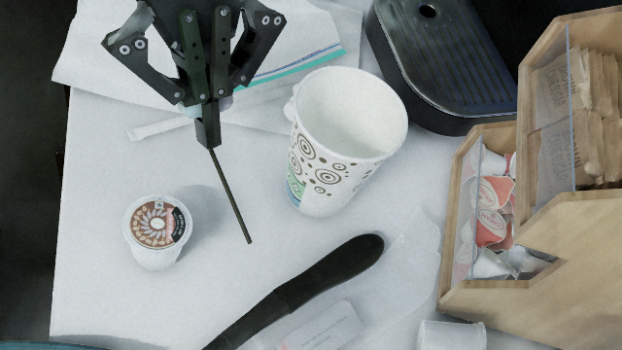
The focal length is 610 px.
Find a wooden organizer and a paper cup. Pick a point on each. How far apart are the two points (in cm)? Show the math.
Wooden organizer: pixel (589, 245), depth ≈ 38.7 cm
Paper cup: pixel (336, 106), depth ≈ 50.5 cm
Gap across the image ≈ 18.6 cm
Depth gap = 50.5 - 38.7 = 11.8 cm
Straight-line distance = √(gap across the image² + depth gap²) = √(18.6² + 11.8²) = 22.0 cm
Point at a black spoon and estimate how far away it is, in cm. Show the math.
Pixel: (272, 304)
Opposite edges: (284, 283), (300, 307)
Size in the image = √((300 - 284)² + (307 - 283)²) = 29 px
Actual size ≈ 2.1 cm
Depth = focal length × actual size / size in the image = 610 × 2.1 / 29 = 44.2 cm
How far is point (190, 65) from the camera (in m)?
0.40
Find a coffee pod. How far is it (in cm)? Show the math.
Pixel: (145, 222)
Opposite edges: (136, 259), (173, 197)
Size in the image = √((173 - 136)² + (259 - 197)²) = 72 px
Actual size ≈ 5.4 cm
Depth = focal length × actual size / size in the image = 610 × 5.4 / 72 = 45.8 cm
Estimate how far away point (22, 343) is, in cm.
42.0
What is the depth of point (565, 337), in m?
0.50
